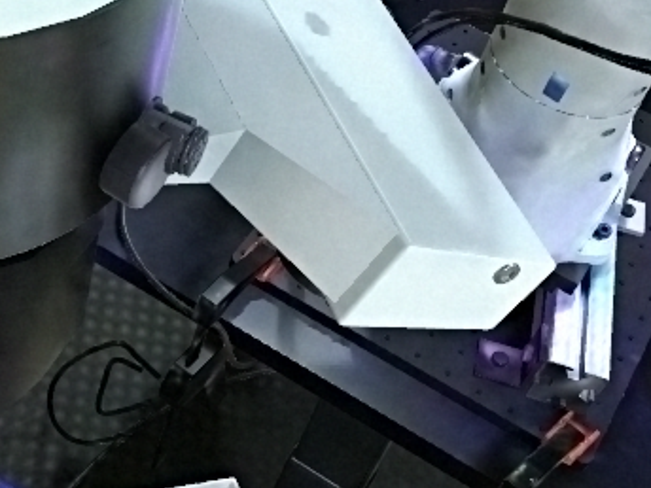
Give me the depth of the spot at pixel (x=619, y=123). Use millimeters.
=> 934 millimeters.
I need the actual distance from the spot at pixel (x=619, y=123) to the spot at pixel (x=212, y=352), not the on-screen one. Use millimeters.
=> 340 millimeters.
How far is the spot at pixel (x=23, y=462) from the spot at pixel (x=38, y=101)? Use millimeters.
=> 1600 millimeters.
If I'm looking through this camera, how far away is the spot at pixel (x=379, y=80)? Use millimeters.
=> 247 millimeters.
Please compute the straight-line distance between the spot at pixel (x=379, y=80) and the spot at pixel (x=246, y=146). Use millimeters.
=> 34 millimeters.
Depth comparison between the spot at pixel (x=246, y=146) and the spot at pixel (x=212, y=352): which is farther?
=> The spot at pixel (x=212, y=352).
